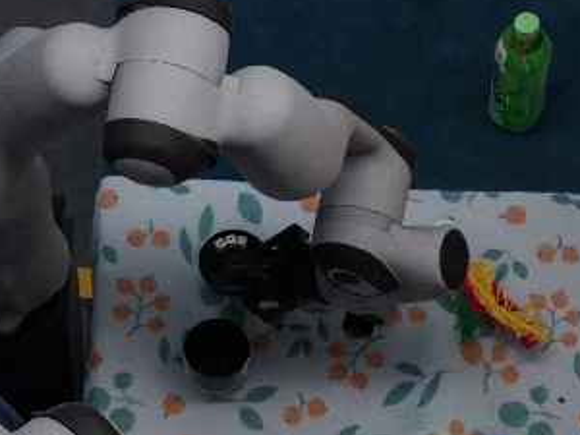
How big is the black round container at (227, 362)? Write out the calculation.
Real size ≈ 8.6 cm
Edges: (216, 319), (216, 391)
Size in pixels = 391 - 319 = 72 px
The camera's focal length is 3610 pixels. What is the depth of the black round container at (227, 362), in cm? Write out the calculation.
Distance = focal length · real size / size in pixels = 3610 · 8.6 / 72 = 431.2 cm
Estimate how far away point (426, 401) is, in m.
4.219
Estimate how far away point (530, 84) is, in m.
4.268
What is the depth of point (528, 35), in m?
4.202
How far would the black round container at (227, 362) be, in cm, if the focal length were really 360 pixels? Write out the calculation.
Distance = focal length · real size / size in pixels = 360 · 8.6 / 72 = 43.0 cm
